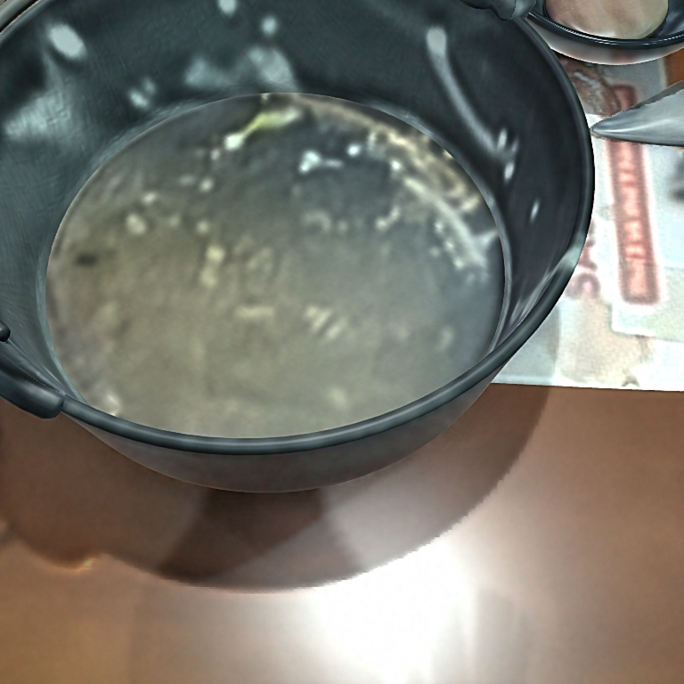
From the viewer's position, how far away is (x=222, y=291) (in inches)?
11.94

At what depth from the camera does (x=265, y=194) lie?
321 mm

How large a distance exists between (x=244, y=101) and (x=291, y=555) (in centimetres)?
15.9

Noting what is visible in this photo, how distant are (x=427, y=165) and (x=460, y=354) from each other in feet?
0.24

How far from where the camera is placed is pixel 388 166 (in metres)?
0.33

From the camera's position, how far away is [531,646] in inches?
10.30

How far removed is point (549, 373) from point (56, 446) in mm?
149

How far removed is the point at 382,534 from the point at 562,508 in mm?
52

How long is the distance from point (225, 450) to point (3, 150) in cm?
12.8

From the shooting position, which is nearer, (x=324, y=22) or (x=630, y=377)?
(x=630, y=377)

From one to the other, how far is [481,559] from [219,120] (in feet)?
0.56

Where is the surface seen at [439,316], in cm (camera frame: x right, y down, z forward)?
(3.0, -0.8, 29.8)

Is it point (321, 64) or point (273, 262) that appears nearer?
point (273, 262)

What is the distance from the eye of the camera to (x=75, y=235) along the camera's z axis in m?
0.31

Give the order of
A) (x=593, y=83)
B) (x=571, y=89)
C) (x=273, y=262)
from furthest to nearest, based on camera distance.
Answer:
(x=593, y=83), (x=273, y=262), (x=571, y=89)

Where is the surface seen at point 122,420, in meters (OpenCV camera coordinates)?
(-0.049, 0.018, 0.220)

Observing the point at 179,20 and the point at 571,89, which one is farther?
the point at 179,20

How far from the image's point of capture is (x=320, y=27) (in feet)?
1.06

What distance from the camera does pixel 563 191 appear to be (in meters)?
0.27

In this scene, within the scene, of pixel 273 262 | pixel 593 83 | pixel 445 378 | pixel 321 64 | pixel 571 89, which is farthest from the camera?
pixel 593 83

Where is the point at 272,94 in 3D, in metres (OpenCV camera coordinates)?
(-0.024, -0.086, 0.342)

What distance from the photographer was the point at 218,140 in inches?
13.11

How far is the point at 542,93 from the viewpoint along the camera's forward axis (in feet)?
0.91
